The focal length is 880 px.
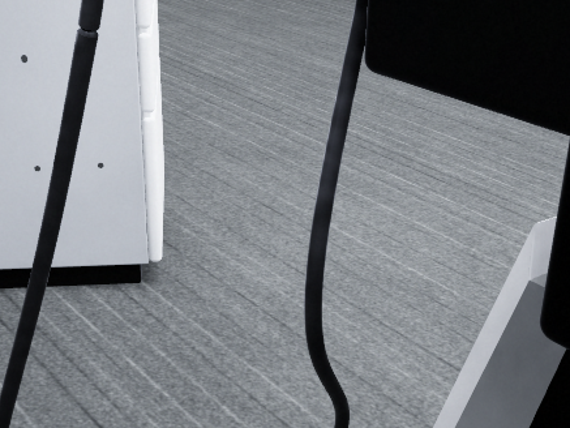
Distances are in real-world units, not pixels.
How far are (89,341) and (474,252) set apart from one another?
2.377 feet

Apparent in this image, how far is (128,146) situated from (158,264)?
0.270m

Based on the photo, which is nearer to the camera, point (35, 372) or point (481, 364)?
point (481, 364)

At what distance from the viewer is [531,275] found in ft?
1.439

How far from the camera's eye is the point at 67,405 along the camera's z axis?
120.0cm

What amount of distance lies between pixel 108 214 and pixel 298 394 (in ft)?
1.451

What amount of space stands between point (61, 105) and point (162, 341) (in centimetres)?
39.0

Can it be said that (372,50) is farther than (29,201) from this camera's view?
No

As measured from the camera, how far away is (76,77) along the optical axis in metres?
0.194

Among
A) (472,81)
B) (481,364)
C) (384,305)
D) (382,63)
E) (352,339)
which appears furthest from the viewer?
(384,305)

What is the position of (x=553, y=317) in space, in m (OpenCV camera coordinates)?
(0.121, 0.047, 0.389)

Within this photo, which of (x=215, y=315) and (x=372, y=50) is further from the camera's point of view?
(x=215, y=315)

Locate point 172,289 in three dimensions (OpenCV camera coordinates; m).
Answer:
(-0.190, 0.127, 1.490)

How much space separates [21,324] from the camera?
234mm

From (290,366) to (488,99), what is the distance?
112.7 centimetres

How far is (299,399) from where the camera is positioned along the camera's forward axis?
121.6cm

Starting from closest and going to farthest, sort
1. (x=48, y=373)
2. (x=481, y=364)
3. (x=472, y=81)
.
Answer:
1. (x=472, y=81)
2. (x=481, y=364)
3. (x=48, y=373)

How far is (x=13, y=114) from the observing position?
1342 mm

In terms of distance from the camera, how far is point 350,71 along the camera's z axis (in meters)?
0.252

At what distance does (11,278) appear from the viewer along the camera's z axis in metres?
1.474

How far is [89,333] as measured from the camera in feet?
4.469

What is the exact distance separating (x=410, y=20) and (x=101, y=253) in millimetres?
1301

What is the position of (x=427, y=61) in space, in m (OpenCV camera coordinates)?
(0.033, -0.035, 0.202)
